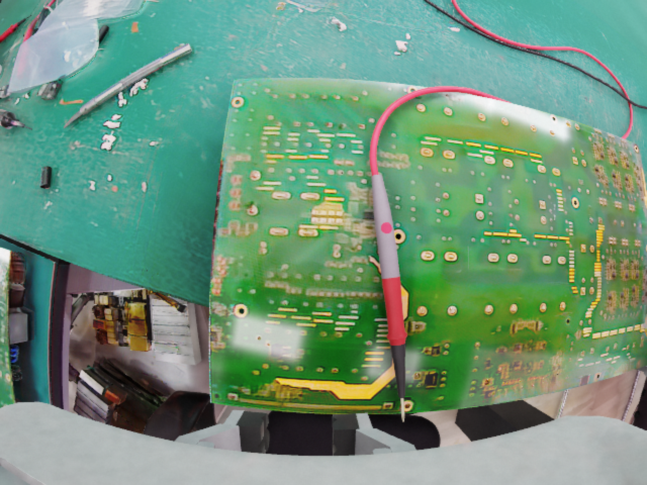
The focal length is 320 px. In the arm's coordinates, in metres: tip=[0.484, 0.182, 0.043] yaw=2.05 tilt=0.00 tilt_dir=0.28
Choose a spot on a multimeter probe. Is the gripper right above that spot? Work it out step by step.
Multimeter probe: at (380, 195)
Going straight down, the gripper lands at: (305, 393)
Offset right in the picture ≈ 0.040 m
Offset up in the picture ≈ 0.107 m
Picture right, in the arm's axes = (cos(yaw), sin(yaw)) = (cos(2.05), sin(2.05)) = (-0.461, 0.887)
Picture up, in the arm's axes = (-sin(yaw), cos(yaw)) = (-0.887, -0.461)
Move = offset right × picture right + offset up × picture up = 0.040 × (-0.461, 0.887) + 0.107 × (-0.887, -0.461) = (-0.113, -0.014) m
Goal = tip + move = (0.484, 0.182) + (-0.113, -0.014) = (0.371, 0.168) m
Distance to move = √((-0.113)² + (-0.014)²) = 0.114 m
Lined up (within 0.02 m)? 0.114 ≥ 0.02, so no
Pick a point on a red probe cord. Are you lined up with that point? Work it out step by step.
Red probe cord: at (372, 153)
Going straight down, the gripper lands at: (305, 393)
Offset right in the picture ≈ 0.036 m
Offset up in the picture ≈ 0.131 m
Picture right, in the arm's axes = (cos(yaw), sin(yaw)) = (cos(2.05), sin(2.05)) = (-0.461, 0.887)
Picture up, in the arm's axes = (-sin(yaw), cos(yaw)) = (-0.887, -0.461)
Move = offset right × picture right + offset up × picture up = 0.036 × (-0.461, 0.887) + 0.131 × (-0.887, -0.461) = (-0.133, -0.028) m
Goal = tip + move = (0.484, 0.182) + (-0.133, -0.028) = (0.351, 0.154) m
Distance to move = √((-0.133)² + (-0.028)²) = 0.136 m
Lined up (within 0.02 m)? 0.136 ≥ 0.02, so no
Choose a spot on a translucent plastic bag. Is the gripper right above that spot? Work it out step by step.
Translucent plastic bag: at (78, 46)
Going straight down, the gripper lands at: (305, 393)
Offset right in the picture ≈ -0.234 m
Offset up in the picture ≈ 0.281 m
Picture right, in the arm's axes = (cos(yaw), sin(yaw)) = (cos(2.05), sin(2.05)) = (-0.461, 0.887)
Picture up, in the arm's axes = (-sin(yaw), cos(yaw)) = (-0.887, -0.461)
Move = offset right × picture right + offset up × picture up = -0.234 × (-0.461, 0.887) + 0.281 × (-0.887, -0.461) = (-0.141, -0.337) m
Goal = tip + move = (0.484, 0.182) + (-0.141, -0.337) = (0.343, -0.155) m
Distance to move = √((-0.141)² + (-0.337)²) = 0.365 m
Lined up (within 0.02 m)? 0.365 ≥ 0.02, so no
